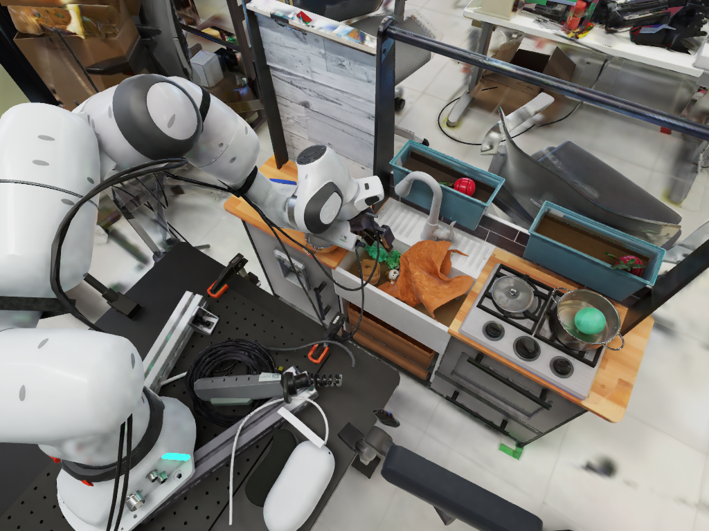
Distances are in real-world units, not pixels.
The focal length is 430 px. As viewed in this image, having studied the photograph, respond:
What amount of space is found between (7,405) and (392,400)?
1.243m

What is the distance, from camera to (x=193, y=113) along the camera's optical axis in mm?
533

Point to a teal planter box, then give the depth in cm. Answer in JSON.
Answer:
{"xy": [570, 236], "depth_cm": 97.5}

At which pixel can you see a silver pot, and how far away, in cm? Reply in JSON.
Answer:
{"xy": [581, 300], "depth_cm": 97.0}

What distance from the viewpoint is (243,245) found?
1.856 meters

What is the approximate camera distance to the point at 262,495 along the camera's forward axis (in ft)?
2.161

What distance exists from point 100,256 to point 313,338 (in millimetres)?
1432

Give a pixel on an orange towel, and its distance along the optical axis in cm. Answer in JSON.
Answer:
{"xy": [431, 272], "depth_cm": 107.6}

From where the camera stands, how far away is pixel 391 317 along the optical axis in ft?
3.753

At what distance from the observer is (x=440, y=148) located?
2.124 meters

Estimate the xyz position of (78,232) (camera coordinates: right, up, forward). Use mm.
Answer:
(-293, 35, 452)

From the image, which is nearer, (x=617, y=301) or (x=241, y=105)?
(x=617, y=301)

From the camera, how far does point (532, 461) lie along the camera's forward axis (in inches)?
53.82

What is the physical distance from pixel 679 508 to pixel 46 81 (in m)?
2.389

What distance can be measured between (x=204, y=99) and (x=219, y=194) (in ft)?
4.616

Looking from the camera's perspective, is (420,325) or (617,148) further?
(617,148)

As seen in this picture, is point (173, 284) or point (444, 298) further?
point (444, 298)

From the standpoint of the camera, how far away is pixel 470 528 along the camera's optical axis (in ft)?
4.190

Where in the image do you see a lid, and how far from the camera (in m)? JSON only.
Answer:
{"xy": [522, 294], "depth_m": 1.003}

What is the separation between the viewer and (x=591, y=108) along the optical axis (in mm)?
2241

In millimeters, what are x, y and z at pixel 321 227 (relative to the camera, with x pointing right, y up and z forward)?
(-67, 77, 864)
